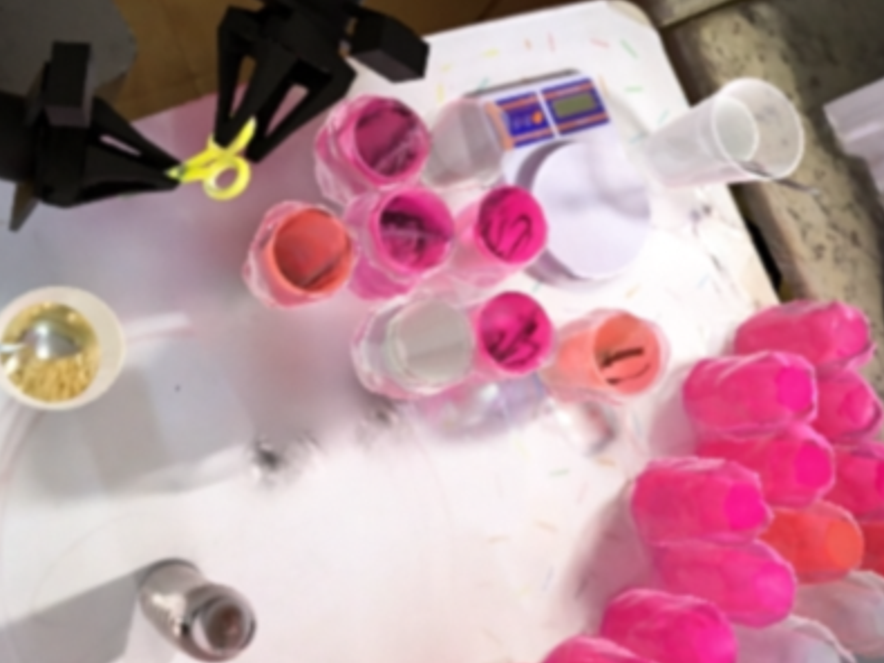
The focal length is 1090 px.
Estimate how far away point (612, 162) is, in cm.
113.5
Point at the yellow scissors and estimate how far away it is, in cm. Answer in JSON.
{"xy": [222, 162], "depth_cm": 70.9}
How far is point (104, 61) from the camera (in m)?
1.502
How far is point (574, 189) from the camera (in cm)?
111.6
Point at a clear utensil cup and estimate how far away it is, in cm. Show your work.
Position in the image: (701, 153)
Opposite edges: (646, 139), (800, 125)
Apparent span = √((800 - 646)² + (139 - 125)²) = 155 px
Physical span ≈ 15.3 cm
Distance = focal length × physical span / apparent span = 1090 × 15.3 / 155 = 107.6 cm
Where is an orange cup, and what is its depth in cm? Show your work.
Position in the image: (301, 263)
Opposite edges: (278, 306), (327, 208)
Apparent span = √((327 - 278)² + (306 - 208)²) = 110 px
Physical span ≈ 10.1 cm
Distance = focal length × physical span / apparent span = 1090 × 10.1 / 110 = 100.1 cm
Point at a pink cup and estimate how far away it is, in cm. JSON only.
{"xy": [482, 220], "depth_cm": 107.7}
